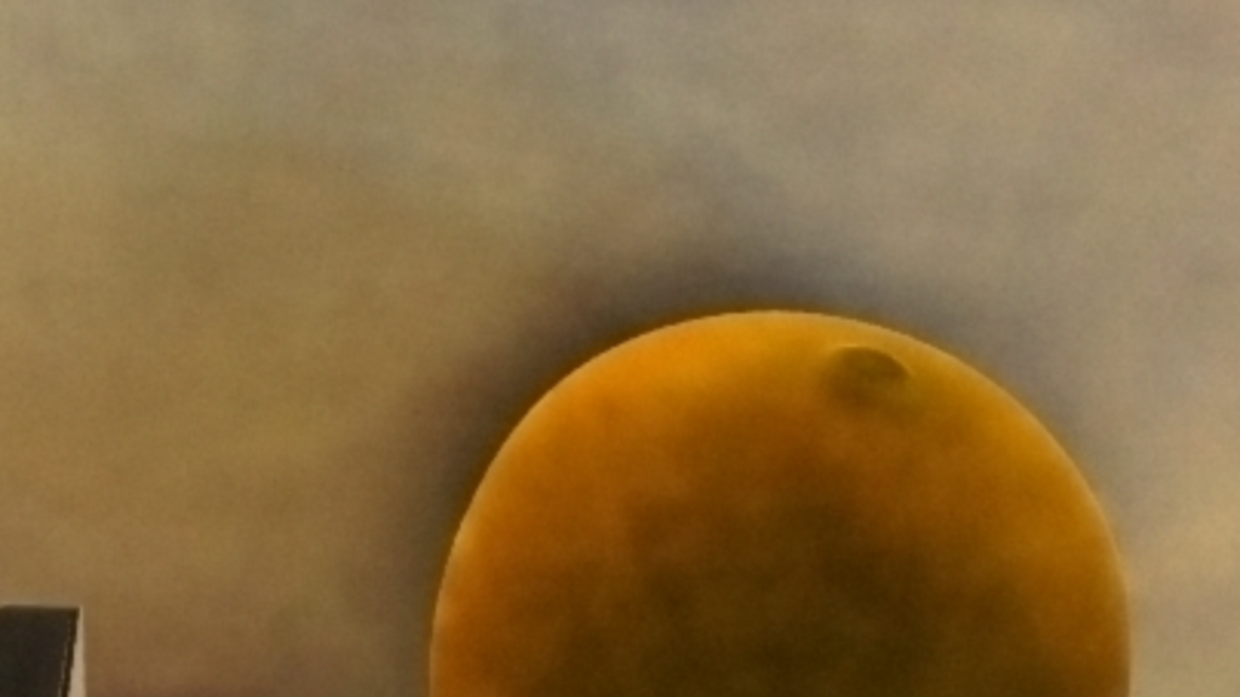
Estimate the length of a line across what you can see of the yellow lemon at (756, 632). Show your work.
True size: about 5.1 cm
Edge pixels: (433, 632), (1132, 632)
Size in the image = 1132 - 433 = 699 px
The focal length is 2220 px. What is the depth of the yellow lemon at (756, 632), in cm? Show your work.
Distance = focal length * true size / size in the image = 2220 * 5.1 / 699 = 16.2 cm
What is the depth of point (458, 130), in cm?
18.1
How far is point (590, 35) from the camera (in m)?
0.177
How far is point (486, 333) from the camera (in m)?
0.192
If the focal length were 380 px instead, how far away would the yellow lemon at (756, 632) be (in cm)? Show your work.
Distance = focal length * true size / size in the image = 380 * 5.1 / 699 = 2.8 cm
